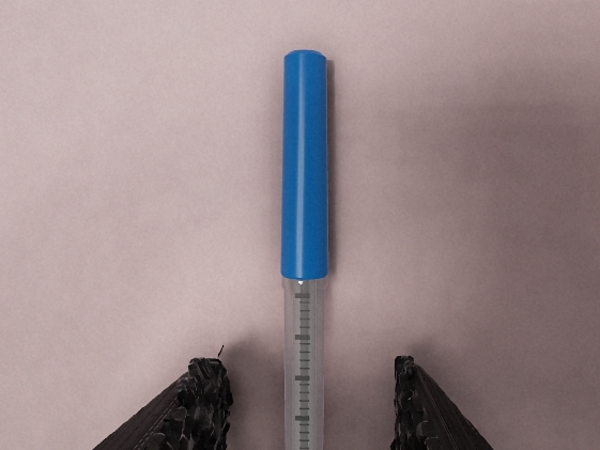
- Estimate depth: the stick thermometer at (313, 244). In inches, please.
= 3.5
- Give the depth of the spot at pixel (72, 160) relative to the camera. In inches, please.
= 3.9
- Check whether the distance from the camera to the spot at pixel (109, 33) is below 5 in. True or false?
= true
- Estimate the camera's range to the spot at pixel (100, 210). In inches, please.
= 3.9
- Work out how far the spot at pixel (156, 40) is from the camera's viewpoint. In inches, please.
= 3.8
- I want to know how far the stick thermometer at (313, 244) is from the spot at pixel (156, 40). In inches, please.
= 1.9
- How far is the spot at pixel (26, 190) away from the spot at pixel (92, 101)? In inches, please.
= 0.9
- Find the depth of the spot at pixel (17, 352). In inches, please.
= 4.1
